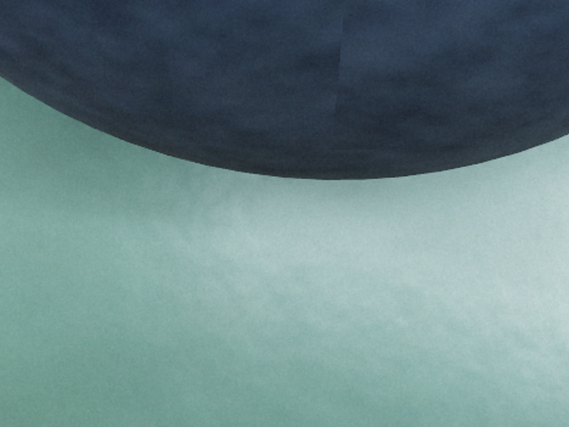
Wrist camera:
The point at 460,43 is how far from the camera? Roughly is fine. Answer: 13 centimeters
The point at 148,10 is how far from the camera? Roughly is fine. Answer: 13 centimeters
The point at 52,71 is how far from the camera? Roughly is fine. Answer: 15 centimeters
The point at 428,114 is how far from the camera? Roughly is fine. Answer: 14 centimeters
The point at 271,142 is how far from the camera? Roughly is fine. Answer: 15 centimeters
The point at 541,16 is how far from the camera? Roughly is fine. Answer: 13 centimeters
